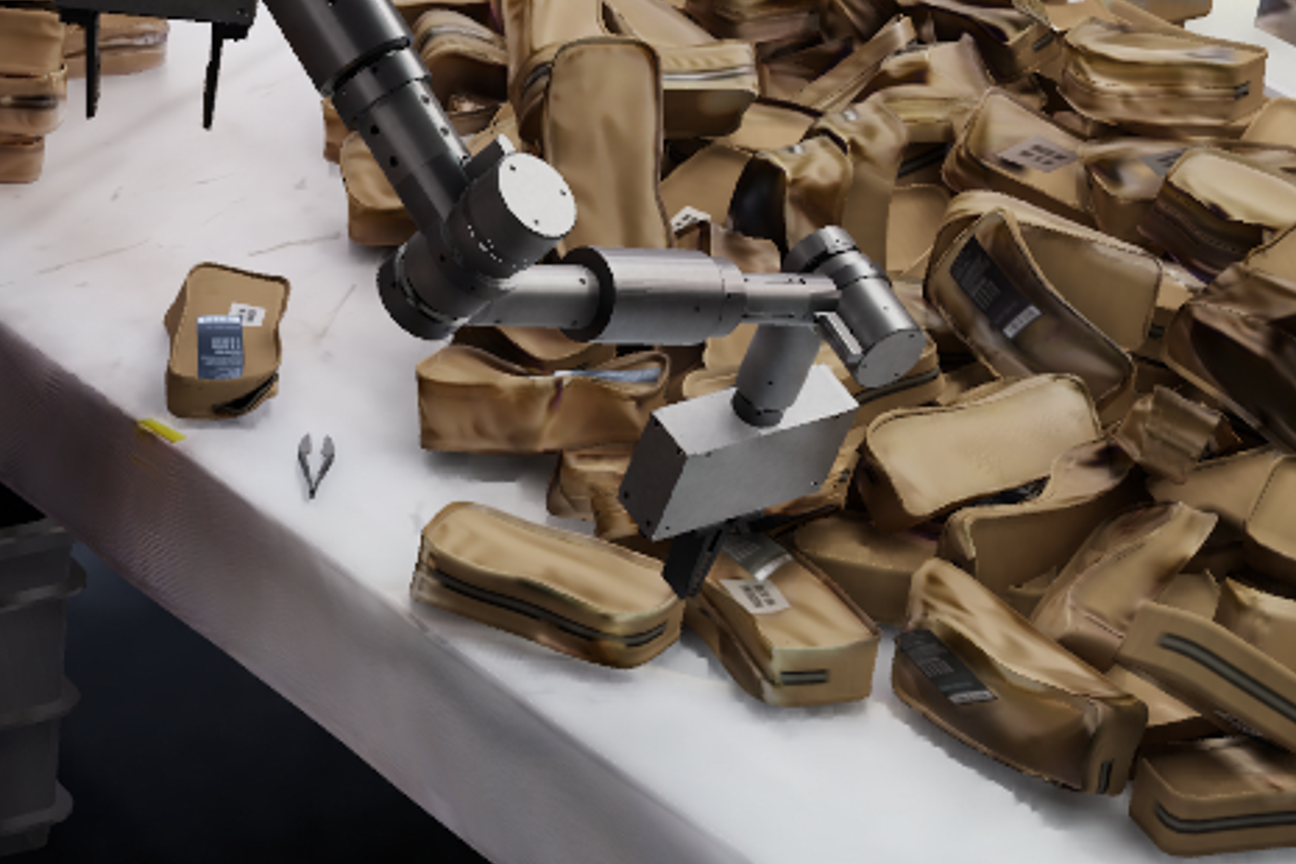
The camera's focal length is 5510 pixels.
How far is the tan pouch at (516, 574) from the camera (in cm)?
386.9
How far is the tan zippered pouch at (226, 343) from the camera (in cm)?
418.2
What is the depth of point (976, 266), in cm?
405.3
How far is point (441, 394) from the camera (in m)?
4.068
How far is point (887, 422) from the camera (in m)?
3.946
